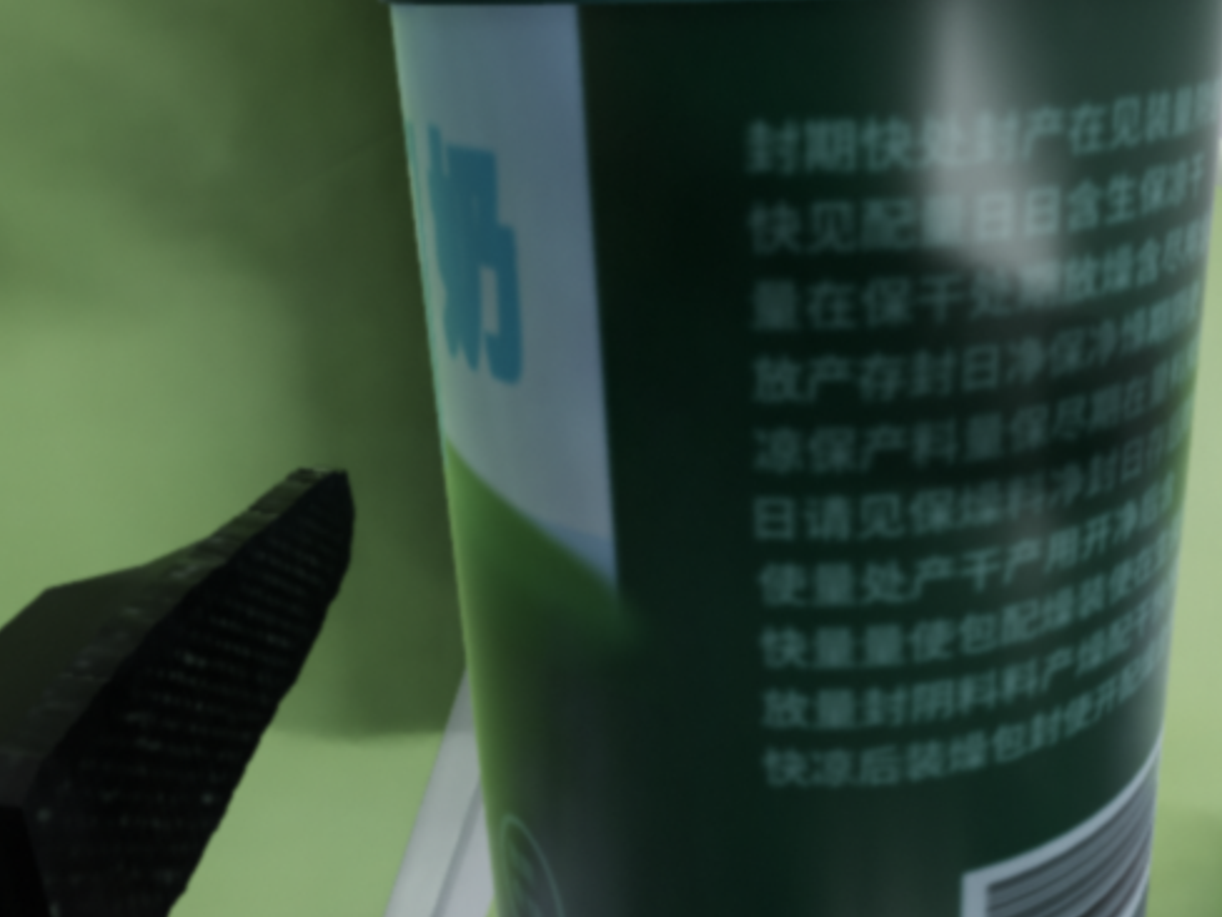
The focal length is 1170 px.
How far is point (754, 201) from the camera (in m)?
0.108
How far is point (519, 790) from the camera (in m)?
0.149
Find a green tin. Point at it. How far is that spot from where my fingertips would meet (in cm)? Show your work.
Where the fingertips would meet: pixel (818, 453), depth ≈ 14.0 cm
Green tin: pixel (785, 241), depth ≈ 10.9 cm
Ahead = object depth − fingertip depth = 10.9 − 14.0 = -3.1 cm
Right of the fingertips ≈ -0.5 cm
Down from the fingertips ≈ -2.2 cm
Straight-line distance = √(ahead² + right² + down²) = √((-3.1)² + (-0.5)² + (-2.2)²) = 3.8 cm
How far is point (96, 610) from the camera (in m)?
0.091
